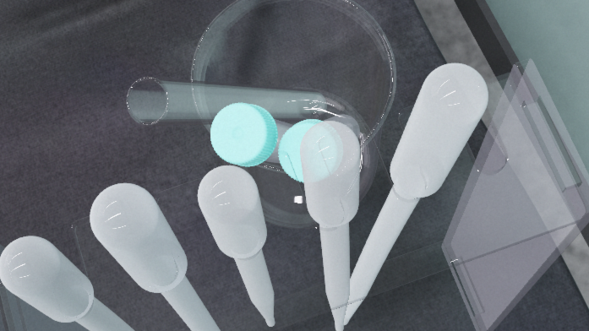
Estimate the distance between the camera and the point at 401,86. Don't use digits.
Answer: Forty-five centimetres.
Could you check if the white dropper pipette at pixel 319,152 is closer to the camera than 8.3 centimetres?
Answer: No.
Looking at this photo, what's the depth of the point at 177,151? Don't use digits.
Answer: Forty-five centimetres.
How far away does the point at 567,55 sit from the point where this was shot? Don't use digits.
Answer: One hundred four centimetres.
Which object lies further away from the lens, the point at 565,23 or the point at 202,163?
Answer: The point at 565,23.
